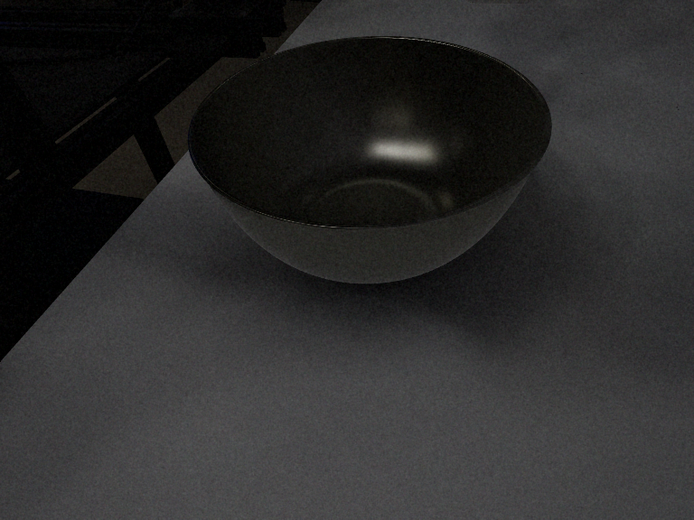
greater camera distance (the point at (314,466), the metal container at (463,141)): metal container at (463,141)
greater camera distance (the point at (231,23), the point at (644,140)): point at (231,23)
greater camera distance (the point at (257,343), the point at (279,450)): point at (257,343)
